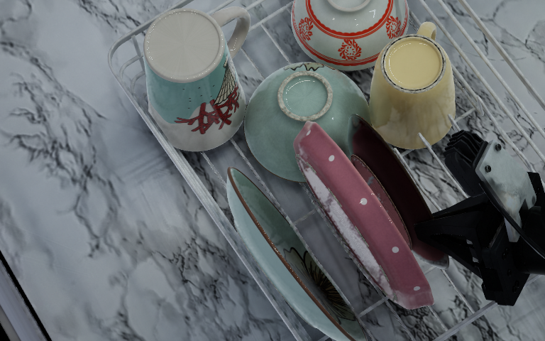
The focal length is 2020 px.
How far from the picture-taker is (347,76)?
1.920 meters

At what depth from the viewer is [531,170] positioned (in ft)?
6.053

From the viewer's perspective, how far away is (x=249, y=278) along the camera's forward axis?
1896mm

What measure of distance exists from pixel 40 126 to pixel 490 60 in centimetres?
44.3

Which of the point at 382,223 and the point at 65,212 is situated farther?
the point at 65,212

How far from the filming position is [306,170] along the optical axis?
1.813m

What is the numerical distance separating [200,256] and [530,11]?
0.407m

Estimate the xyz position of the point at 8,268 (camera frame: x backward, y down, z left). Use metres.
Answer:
(-2.004, 0.098, 0.262)

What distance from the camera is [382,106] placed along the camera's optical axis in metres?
1.854

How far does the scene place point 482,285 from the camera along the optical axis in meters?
1.699

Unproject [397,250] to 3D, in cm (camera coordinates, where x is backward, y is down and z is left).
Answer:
(-171.2, 6.8, -10.6)

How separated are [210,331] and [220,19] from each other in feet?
0.950

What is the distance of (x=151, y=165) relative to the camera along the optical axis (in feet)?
6.373

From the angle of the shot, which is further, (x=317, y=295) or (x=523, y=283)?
(x=317, y=295)

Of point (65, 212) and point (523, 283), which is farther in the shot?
point (65, 212)

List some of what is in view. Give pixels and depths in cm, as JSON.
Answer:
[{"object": "white wire dish rack", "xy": [194, 180], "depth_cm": 187.4}, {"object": "pink scalloped plate", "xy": [409, 290], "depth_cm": 174.2}, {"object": "yellow mug", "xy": [410, 67], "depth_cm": 182.5}, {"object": "tall mug", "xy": [203, 95], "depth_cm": 182.0}]

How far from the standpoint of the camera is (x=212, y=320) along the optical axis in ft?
6.177

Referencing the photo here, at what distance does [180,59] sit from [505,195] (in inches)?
13.00
